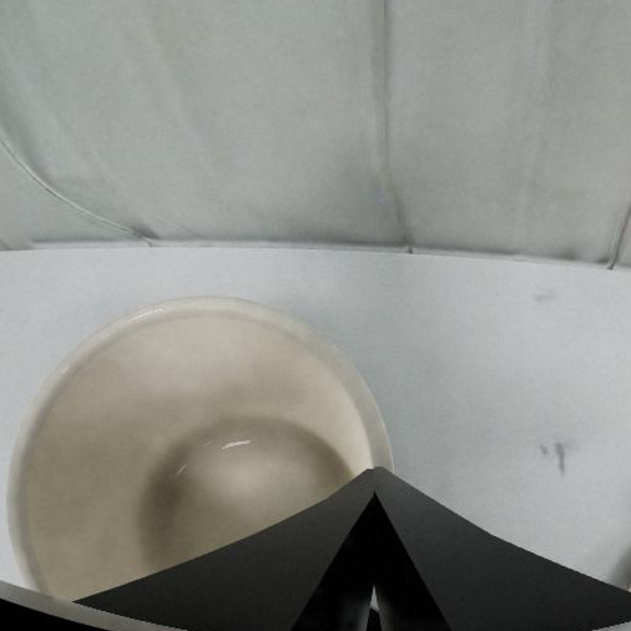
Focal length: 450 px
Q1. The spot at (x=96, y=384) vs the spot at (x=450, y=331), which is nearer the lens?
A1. the spot at (x=96, y=384)

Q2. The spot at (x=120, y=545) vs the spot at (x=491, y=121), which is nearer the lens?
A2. the spot at (x=120, y=545)

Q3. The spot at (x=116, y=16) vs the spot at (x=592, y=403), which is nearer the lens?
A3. the spot at (x=116, y=16)

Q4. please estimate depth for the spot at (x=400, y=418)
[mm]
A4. It's about 179 millimeters away.

